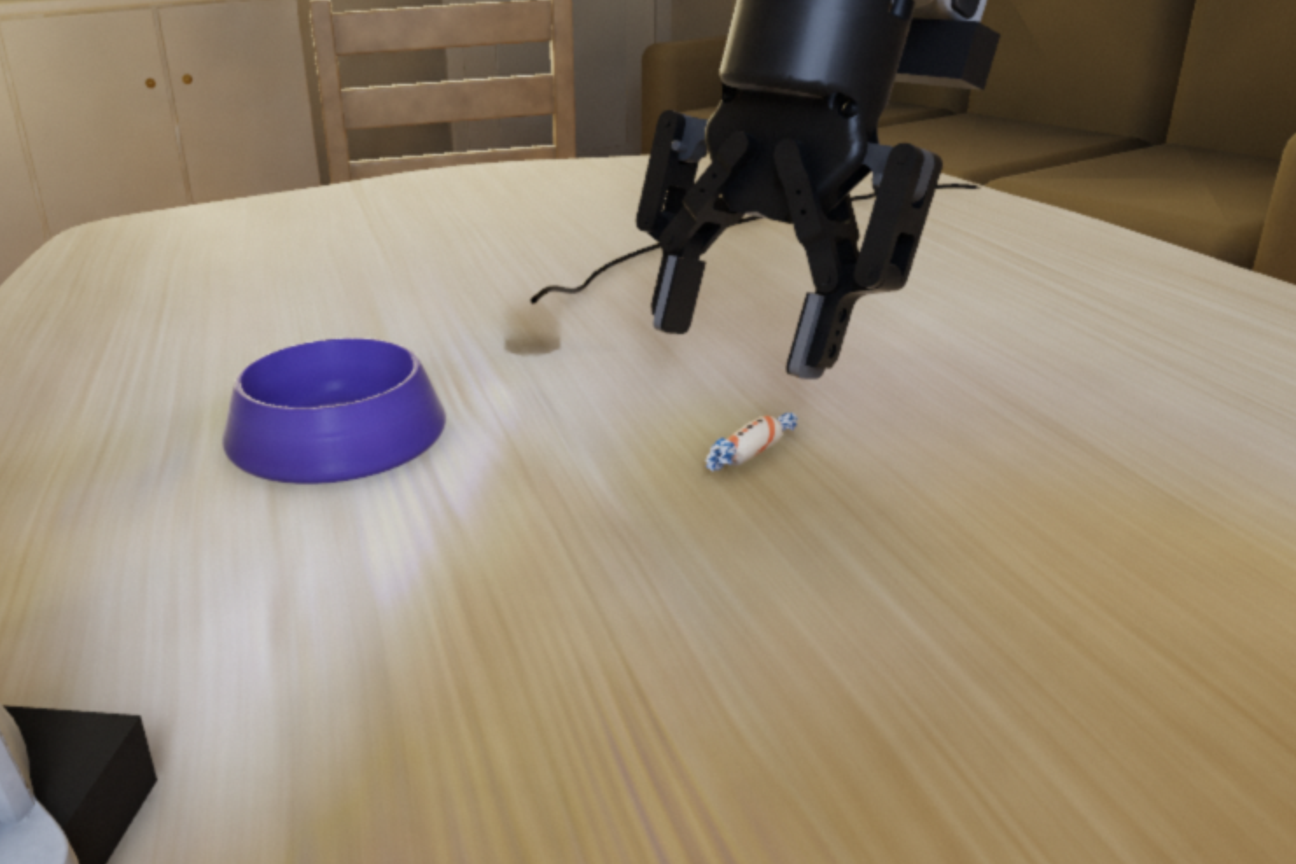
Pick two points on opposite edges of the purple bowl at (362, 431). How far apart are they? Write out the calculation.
Physical size: about 11.1 cm
Edges: (225, 421), (438, 400)
Size in pixels = sqrt((438 - 225)^2 + (421 - 400)^2) = 214 px
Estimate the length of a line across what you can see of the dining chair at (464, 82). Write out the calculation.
Physical size: about 39.0 cm
Edges: (320, 92), (573, 75)
Size in pixels = sqrt((573 - 320)^2 + (92 - 75)^2) = 254 px
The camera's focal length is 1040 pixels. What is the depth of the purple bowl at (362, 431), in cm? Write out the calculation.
Depth = focal length * physical size / size in pixels = 1040 * 11.1 / 214 = 53.9 cm
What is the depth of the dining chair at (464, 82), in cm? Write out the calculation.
Depth = focal length * physical size / size in pixels = 1040 * 39.0 / 254 = 159.7 cm
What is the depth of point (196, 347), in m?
0.704
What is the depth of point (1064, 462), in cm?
49.9
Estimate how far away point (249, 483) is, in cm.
52.4
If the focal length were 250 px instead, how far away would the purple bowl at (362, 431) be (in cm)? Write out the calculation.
Depth = focal length * physical size / size in pixels = 250 * 11.1 / 214 = 13.0 cm
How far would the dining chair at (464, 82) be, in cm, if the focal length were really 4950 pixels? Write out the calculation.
Depth = focal length * physical size / size in pixels = 4950 * 39.0 / 254 = 760.0 cm
